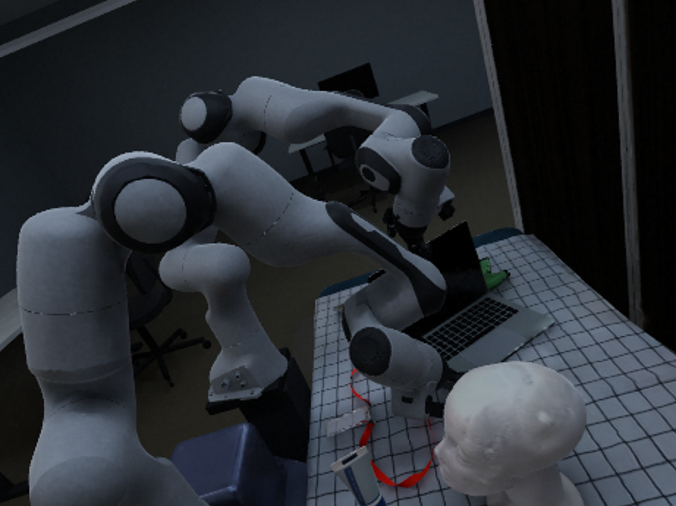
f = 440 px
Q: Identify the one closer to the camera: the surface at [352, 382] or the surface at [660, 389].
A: The surface at [660, 389]
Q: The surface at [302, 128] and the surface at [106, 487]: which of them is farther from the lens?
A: The surface at [302, 128]
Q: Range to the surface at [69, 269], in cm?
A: 48.9 cm
